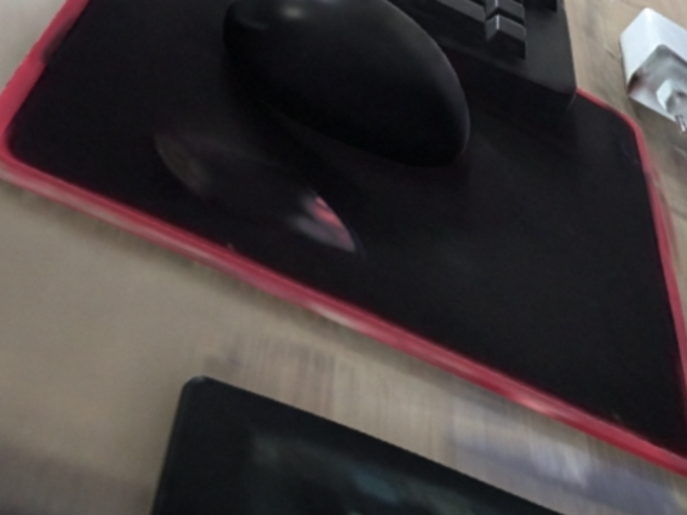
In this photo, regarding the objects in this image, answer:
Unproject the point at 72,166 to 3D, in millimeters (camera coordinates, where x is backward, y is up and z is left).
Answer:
(-267, 24, 73)

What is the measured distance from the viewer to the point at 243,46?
32.0cm

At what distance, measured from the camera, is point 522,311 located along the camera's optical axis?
31.7 cm

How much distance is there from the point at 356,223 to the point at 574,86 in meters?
0.15

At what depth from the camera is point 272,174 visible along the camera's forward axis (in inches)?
11.97

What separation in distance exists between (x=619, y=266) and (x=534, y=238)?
0.04 m

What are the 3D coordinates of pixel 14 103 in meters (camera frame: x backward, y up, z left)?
(-0.272, 0.042, 0.089)

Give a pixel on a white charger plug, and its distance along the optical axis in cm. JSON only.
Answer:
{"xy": [686, 90], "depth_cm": 46.3}

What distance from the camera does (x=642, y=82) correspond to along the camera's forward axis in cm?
47.3

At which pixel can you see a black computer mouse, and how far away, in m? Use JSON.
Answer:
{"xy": [322, 53], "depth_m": 0.315}

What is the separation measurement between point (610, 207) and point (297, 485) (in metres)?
0.23

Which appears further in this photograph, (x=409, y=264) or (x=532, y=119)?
(x=532, y=119)

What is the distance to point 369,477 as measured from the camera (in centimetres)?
22.5

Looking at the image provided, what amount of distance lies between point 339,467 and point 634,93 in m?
0.32

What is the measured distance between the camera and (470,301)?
30.8 centimetres

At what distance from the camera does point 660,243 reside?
390mm

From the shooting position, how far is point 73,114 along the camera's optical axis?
0.28 meters
